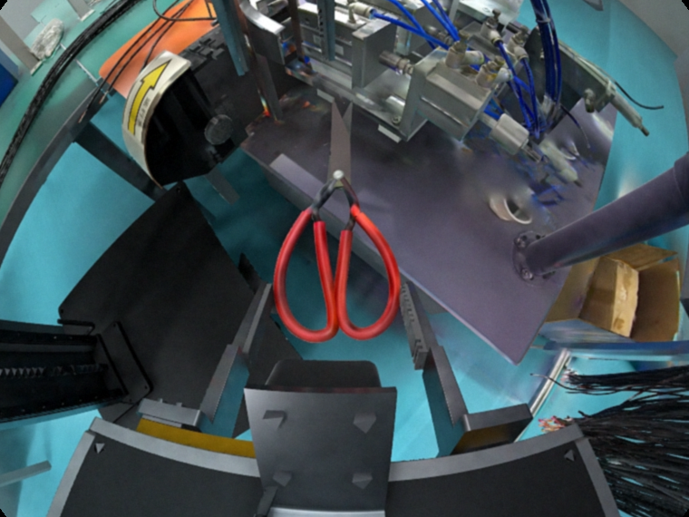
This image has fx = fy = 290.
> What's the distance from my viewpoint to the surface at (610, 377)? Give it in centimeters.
26.1 cm from the camera.
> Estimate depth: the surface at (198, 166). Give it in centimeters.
Its depth is about 29.8 cm.
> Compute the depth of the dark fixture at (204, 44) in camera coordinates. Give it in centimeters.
Roughly 21.8 cm.
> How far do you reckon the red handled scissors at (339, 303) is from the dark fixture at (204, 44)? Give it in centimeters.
Roughly 28.5 cm in a straight line.
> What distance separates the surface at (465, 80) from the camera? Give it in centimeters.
Estimated at 16.9 cm.
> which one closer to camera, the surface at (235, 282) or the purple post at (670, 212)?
It's the purple post at (670, 212).
